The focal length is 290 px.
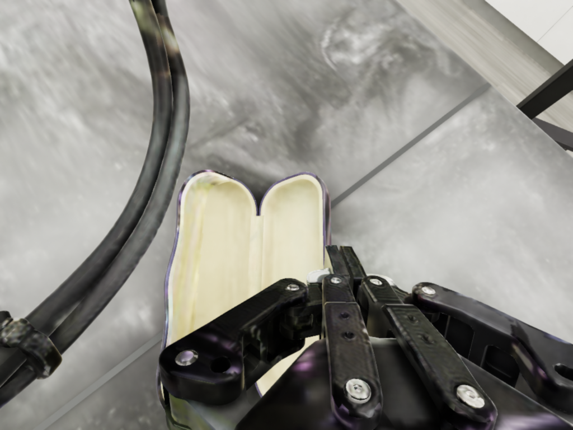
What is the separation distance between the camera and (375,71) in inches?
10.89

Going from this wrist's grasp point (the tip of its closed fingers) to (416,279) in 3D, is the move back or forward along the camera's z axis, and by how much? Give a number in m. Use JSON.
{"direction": "forward", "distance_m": 0.058}

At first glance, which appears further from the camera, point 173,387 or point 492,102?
point 492,102

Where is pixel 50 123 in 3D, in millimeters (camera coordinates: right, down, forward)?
(-205, -79, 256)

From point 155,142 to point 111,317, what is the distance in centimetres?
18.5

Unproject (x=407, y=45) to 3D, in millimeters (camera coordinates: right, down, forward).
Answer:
(117, -164, 285)

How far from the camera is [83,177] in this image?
0.243 m

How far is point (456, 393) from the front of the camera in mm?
68

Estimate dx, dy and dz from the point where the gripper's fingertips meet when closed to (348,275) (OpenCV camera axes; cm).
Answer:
(-0.1, 0.0, -3.7)

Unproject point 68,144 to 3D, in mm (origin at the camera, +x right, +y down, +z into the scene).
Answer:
(-185, -60, 251)

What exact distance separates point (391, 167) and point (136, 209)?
0.719 feet

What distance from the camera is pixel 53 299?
0.056 meters

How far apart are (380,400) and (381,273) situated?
0.170 metres

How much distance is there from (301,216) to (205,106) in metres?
0.137

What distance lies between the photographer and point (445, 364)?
7.5 cm

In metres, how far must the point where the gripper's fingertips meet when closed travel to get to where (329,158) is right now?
0.113

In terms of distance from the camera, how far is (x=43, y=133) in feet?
0.830

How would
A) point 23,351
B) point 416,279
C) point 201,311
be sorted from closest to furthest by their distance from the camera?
1. point 23,351
2. point 201,311
3. point 416,279

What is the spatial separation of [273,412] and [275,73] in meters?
0.272

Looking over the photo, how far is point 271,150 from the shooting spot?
25.3 centimetres

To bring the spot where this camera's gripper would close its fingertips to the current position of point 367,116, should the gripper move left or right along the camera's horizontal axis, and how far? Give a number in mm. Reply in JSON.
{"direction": "right", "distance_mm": 44}

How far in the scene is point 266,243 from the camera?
0.738ft

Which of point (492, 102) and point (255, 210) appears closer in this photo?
point (255, 210)

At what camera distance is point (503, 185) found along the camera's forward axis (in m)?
0.248

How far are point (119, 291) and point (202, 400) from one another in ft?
0.583

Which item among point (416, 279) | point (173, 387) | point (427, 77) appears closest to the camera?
point (173, 387)
